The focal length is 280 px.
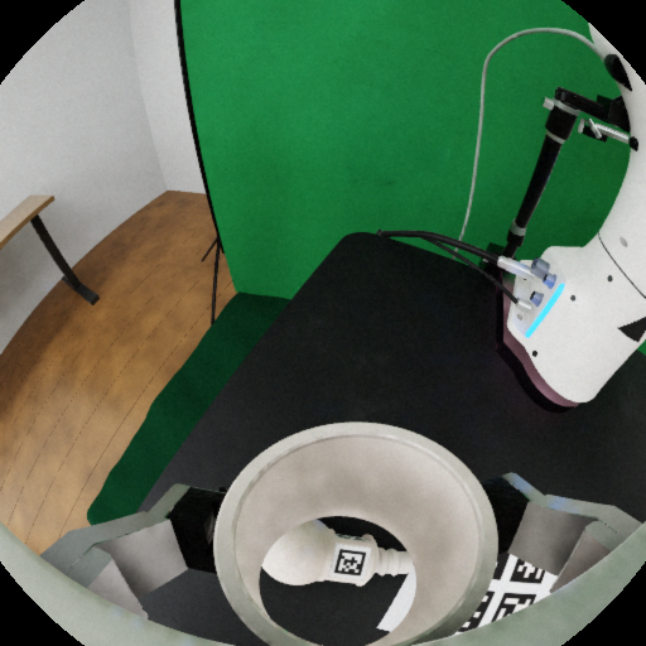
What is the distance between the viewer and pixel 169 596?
0.432 feet

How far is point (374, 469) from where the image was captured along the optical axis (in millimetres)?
78

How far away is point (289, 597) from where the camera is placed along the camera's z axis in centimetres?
14.7

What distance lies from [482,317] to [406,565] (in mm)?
302

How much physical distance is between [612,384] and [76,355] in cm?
199.5

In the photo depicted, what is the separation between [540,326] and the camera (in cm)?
22.4

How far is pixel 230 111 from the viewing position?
65.0 centimetres

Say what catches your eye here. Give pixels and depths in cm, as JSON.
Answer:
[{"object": "white lamp shade", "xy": [380, 459], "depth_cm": 7.3}]

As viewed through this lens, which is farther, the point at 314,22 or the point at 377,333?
the point at 314,22

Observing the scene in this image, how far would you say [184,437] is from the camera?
0.886 metres

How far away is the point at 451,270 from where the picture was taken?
1.246 ft

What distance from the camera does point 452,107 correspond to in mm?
453

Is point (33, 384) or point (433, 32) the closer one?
point (433, 32)

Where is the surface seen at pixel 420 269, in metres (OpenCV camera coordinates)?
(0.141, -0.078, 0.378)

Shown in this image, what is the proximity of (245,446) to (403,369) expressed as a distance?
0.177m

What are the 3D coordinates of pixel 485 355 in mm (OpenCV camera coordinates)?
(194, 39, 291)

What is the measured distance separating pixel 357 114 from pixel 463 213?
38.3 cm

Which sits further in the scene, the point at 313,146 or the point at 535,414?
the point at 313,146
